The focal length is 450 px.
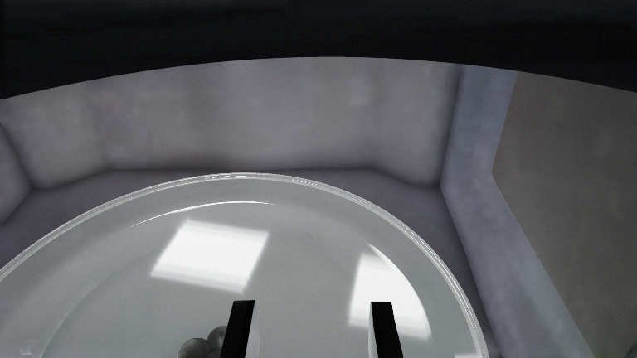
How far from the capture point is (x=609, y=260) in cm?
13.1

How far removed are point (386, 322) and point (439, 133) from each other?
0.165 m

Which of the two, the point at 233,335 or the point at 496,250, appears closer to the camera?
the point at 233,335

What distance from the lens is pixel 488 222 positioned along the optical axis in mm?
226

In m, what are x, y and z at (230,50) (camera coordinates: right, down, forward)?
(-0.004, -0.005, 0.018)

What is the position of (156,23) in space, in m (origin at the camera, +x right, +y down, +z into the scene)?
(-0.008, -0.007, 0.021)

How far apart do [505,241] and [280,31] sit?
21.0 centimetres

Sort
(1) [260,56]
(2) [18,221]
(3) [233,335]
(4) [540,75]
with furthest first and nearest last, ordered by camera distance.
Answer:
(2) [18,221] > (4) [540,75] > (3) [233,335] > (1) [260,56]

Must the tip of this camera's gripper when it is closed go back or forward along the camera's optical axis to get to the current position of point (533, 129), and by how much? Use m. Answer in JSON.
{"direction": "forward", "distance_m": 0.023}

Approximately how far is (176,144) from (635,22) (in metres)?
0.308

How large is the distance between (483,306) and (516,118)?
0.094 m

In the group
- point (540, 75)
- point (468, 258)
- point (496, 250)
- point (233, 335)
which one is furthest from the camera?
point (468, 258)

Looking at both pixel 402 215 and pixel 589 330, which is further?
pixel 402 215

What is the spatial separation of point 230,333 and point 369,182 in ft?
0.612

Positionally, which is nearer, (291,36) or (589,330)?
(291,36)

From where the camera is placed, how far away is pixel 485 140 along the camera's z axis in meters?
0.230

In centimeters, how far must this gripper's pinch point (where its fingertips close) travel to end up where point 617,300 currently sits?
9.2

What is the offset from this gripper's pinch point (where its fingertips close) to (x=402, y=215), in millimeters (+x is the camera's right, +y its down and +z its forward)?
(55, -26, 126)

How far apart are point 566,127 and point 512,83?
52 mm

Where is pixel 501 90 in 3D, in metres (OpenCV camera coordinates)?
(0.086, -0.042, 0.210)

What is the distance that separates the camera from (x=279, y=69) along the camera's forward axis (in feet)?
0.903

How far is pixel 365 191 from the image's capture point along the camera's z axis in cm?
29.8

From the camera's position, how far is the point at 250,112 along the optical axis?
0.292 meters

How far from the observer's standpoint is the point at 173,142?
306 millimetres

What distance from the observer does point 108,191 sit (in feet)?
0.976

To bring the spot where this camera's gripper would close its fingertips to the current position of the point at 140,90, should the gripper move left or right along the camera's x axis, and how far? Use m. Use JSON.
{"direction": "left", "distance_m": 0.111}

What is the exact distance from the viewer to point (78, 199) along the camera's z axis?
0.291 metres
